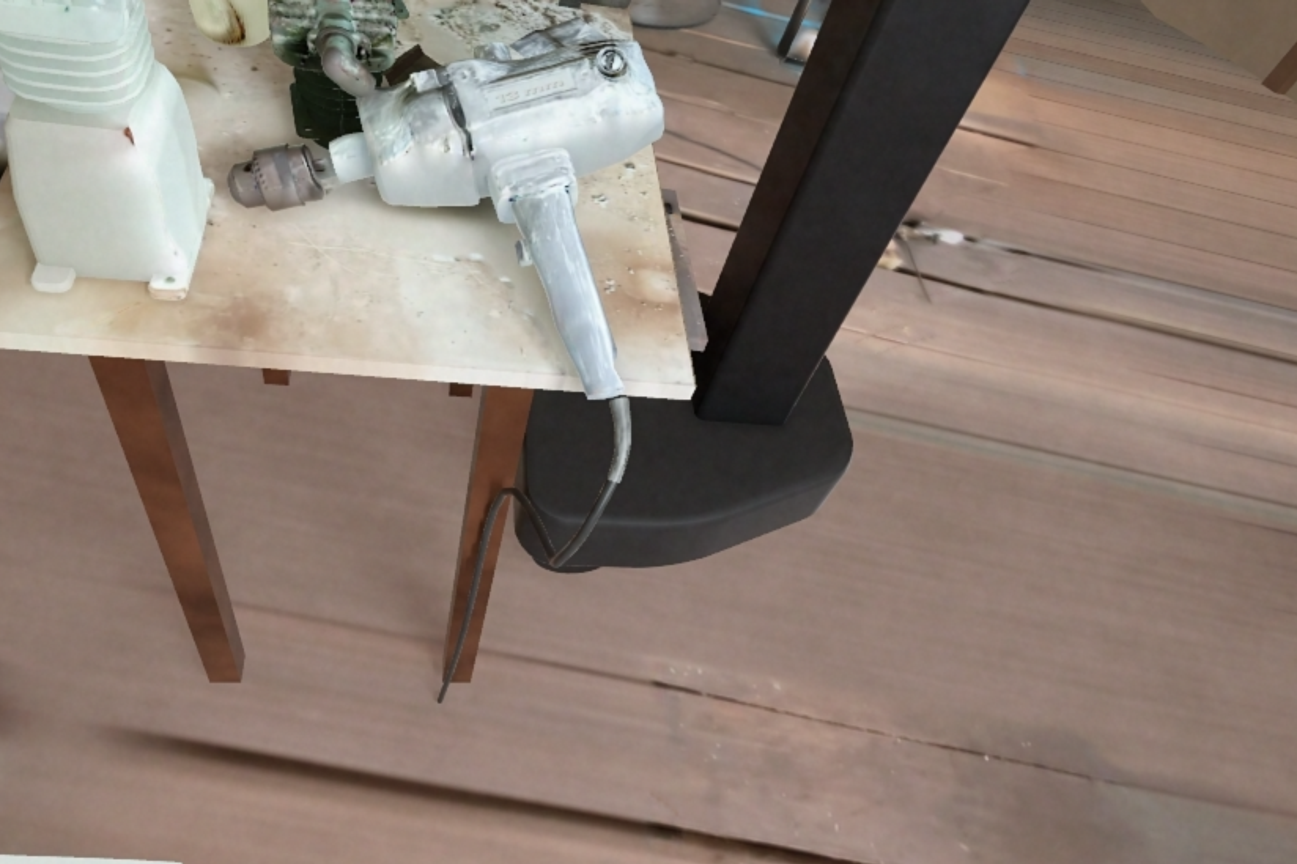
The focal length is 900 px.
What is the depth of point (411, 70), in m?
0.956
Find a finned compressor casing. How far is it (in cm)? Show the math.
Location: (99, 73)
Endpoints: (9, 166), (188, 114)
Size in pixels = sqrt((188 - 9)**2 + (166 - 114)**2) = 186 px
Physical size ~ 13.0 cm
Distance from the camera = focal length * physical size / size in pixels = 900 * 13.0 / 186 = 62.9 cm
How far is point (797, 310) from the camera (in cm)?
132.9
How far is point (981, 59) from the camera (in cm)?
101.9
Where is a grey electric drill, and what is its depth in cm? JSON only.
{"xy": [532, 112], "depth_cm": 73.8}
